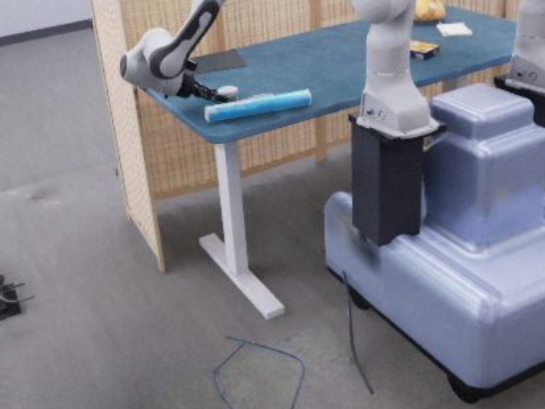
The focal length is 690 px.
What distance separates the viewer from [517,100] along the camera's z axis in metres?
1.907

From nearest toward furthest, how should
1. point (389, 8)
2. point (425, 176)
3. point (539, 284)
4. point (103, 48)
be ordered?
point (389, 8) < point (539, 284) < point (425, 176) < point (103, 48)

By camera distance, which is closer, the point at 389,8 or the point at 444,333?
the point at 389,8

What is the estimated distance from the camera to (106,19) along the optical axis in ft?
7.857

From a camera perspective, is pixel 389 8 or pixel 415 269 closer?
pixel 389 8

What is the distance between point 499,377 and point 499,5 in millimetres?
1664

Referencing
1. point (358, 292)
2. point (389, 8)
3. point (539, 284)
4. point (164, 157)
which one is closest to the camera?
point (389, 8)

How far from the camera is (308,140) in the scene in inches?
130.07

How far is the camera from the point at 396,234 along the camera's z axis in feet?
6.651

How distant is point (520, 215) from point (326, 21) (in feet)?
4.790

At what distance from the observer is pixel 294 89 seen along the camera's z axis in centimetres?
217.6

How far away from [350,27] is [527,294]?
1346mm

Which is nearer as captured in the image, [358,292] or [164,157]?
[358,292]

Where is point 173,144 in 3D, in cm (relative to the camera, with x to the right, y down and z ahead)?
(-42.8, -26.0, 295.6)

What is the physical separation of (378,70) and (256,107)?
1.229 ft

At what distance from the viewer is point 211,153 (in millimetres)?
3045

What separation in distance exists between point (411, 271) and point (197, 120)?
0.734 meters

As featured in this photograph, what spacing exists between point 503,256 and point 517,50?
0.591 meters

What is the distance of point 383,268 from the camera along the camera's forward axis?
2.070 m

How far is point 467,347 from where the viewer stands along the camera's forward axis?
1835 millimetres

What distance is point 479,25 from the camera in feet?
8.639

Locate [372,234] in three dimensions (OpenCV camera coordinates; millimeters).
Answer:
(285, 82, 2030)

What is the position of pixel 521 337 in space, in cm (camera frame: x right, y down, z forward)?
(62.7, 33.1, 184.8)
